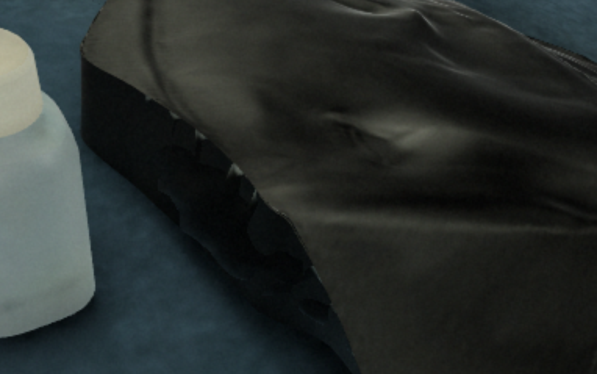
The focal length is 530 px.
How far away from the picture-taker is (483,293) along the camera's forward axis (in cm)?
19.1

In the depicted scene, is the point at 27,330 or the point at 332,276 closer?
the point at 332,276

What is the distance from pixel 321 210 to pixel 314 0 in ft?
0.591

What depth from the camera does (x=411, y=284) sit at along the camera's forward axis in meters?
0.183

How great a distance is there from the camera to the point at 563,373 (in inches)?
7.86

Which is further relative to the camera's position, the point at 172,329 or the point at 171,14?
the point at 171,14

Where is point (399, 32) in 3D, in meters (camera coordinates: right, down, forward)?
(0.056, -0.085, 0.290)

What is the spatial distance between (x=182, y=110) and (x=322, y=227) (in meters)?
0.082

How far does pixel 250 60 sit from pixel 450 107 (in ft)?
0.302

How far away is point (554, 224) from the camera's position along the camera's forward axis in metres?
0.200

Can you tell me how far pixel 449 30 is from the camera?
33.5 centimetres

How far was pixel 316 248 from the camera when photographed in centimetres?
17.3

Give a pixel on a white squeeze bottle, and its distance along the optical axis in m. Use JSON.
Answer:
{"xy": [39, 229], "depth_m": 0.170}

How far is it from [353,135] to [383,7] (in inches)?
6.15

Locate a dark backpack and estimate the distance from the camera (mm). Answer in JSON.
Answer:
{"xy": [524, 301], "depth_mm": 196}

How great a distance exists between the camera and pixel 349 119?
0.221 metres

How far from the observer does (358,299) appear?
0.587ft

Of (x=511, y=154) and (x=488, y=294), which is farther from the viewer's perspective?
(x=511, y=154)

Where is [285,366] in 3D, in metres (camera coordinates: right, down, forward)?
(-0.005, 0.073, 0.212)
